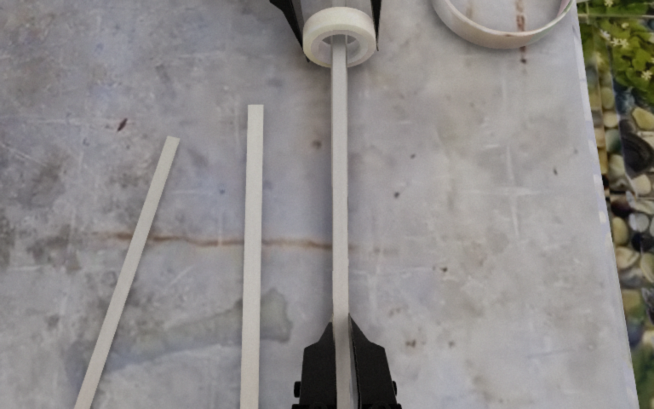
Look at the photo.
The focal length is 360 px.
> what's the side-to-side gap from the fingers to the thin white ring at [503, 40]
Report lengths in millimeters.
Right: 98 mm
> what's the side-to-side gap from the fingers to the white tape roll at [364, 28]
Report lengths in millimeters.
Right: 13 mm
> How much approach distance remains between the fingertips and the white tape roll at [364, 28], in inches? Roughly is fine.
2 in
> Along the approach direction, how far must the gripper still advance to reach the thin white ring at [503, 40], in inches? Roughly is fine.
3 in
